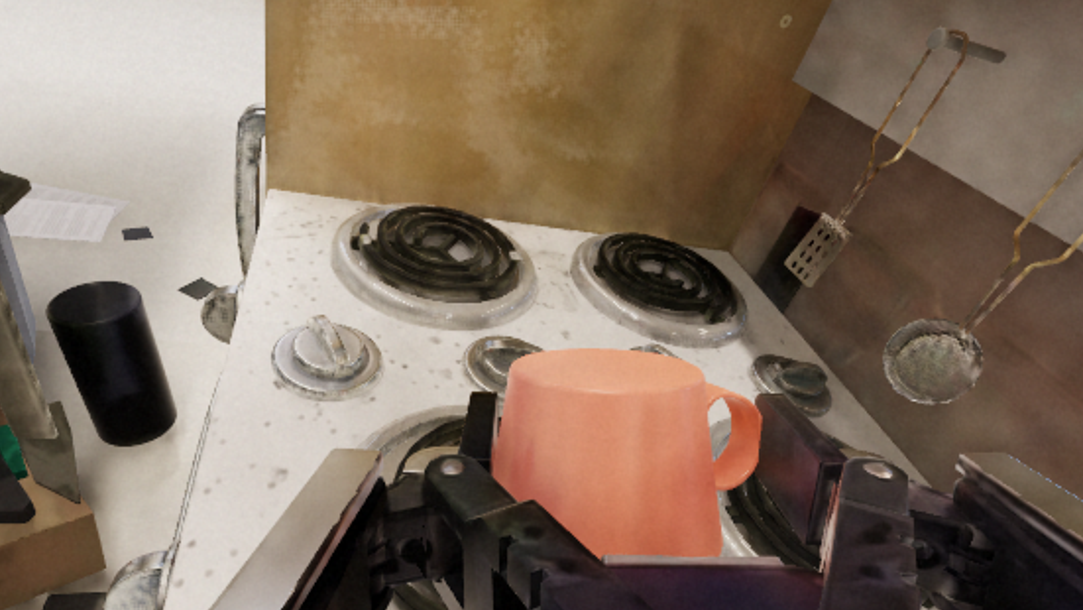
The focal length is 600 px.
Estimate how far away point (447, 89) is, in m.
0.40
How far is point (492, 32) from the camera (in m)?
0.38
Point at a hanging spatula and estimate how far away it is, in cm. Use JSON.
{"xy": [830, 227], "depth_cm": 35.6}
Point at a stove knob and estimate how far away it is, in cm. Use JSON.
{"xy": [329, 357], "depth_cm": 28.3}
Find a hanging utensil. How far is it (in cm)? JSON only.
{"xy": [948, 359], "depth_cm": 28.7}
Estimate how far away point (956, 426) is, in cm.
33.5
